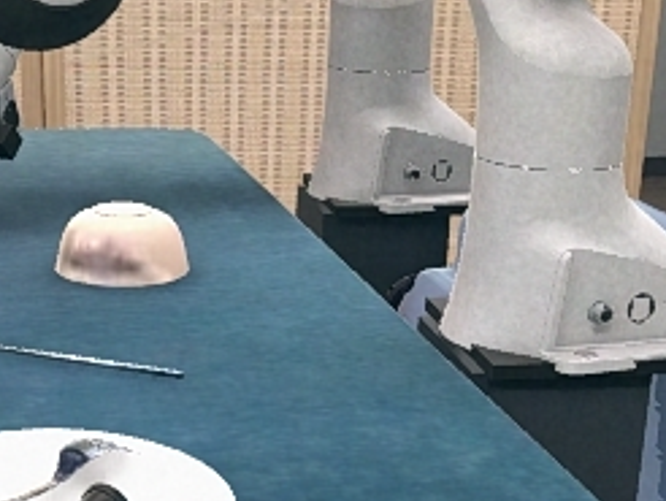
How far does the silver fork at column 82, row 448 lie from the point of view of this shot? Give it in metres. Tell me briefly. Depth: 0.792 m.
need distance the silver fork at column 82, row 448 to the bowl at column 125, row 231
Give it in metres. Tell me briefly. About 0.441 m, straight-line.
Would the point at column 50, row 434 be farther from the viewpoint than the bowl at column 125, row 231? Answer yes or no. no
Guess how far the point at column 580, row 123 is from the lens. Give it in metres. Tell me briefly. Its depth is about 1.029 m.
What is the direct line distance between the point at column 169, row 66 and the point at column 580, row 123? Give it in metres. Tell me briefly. Approximately 1.373 m.
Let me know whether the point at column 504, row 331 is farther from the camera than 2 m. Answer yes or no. no
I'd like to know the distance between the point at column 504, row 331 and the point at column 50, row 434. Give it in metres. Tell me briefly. roughly 0.371 m
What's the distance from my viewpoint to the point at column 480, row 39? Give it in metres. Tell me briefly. 1.059 m or so.
